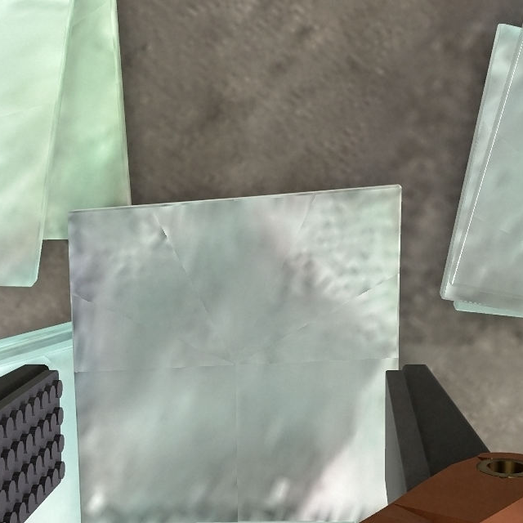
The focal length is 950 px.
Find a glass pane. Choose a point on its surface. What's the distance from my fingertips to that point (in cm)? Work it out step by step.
Where the fingertips would meet: at (229, 417), depth ~ 17.2 cm
Glass pane: at (84, 139), depth ~ 19.6 cm
Forward = object depth - fingertip depth = 19.6 - 17.2 = 2.4 cm
Right of the fingertips ~ -3.3 cm
Down from the fingertips ~ -5.4 cm
Total distance = sqrt(forward**2 + right**2 + down**2) = sqrt(2.4**2 + (-3.3)**2 + (-5.4)**2) = 6.8 cm
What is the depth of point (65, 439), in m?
0.19
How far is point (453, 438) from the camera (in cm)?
12.1
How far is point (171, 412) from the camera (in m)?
0.19
